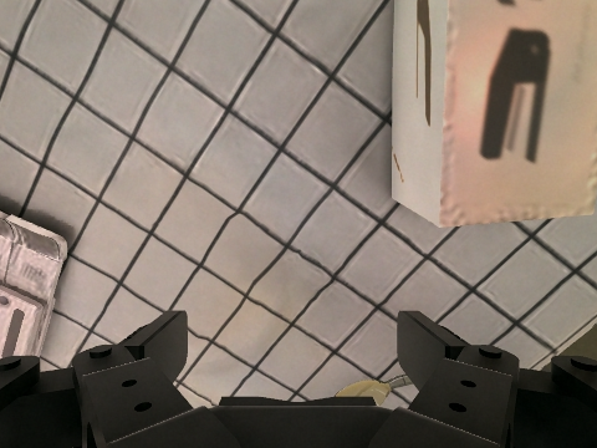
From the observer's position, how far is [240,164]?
0.188 meters

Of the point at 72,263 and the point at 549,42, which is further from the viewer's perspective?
the point at 72,263

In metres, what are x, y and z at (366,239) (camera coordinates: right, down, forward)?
(0.043, 0.010, 0.201)

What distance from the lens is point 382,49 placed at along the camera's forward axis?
0.166m

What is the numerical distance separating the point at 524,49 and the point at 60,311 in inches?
12.02

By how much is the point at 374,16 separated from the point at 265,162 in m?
0.094

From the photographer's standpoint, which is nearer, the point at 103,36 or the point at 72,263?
the point at 103,36

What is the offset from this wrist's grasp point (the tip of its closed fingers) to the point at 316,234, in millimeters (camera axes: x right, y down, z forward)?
(14, -37, 72)

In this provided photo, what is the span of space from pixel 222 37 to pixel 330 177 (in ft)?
0.318

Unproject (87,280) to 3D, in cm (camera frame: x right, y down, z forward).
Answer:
(-14.8, 4.0, 21.5)

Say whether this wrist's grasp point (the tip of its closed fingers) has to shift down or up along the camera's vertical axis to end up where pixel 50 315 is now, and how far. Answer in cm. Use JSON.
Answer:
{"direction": "down", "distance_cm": 2.2}

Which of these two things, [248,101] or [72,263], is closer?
[248,101]

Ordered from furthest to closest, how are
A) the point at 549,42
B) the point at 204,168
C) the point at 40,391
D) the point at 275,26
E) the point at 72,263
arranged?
the point at 72,263 > the point at 204,168 > the point at 275,26 > the point at 549,42 > the point at 40,391

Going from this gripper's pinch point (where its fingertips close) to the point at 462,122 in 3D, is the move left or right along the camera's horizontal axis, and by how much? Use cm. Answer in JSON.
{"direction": "right", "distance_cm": 6.6}

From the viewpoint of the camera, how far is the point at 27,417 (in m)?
0.068

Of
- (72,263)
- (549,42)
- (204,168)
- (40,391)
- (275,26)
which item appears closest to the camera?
(40,391)

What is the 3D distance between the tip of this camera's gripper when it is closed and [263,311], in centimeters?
9.4

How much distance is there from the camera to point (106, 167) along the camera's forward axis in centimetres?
19.0

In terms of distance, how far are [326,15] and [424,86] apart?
0.069 meters

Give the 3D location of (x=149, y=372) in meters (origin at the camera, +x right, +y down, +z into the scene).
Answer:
(-0.029, 0.028, 0.059)

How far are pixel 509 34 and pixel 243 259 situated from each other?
0.565ft

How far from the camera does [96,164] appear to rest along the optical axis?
189mm

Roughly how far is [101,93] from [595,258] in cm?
31.2

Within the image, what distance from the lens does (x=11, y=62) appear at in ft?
0.566

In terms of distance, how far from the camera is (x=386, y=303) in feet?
0.705

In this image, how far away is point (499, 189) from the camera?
0.432 feet

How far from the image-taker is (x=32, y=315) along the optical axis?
203 mm
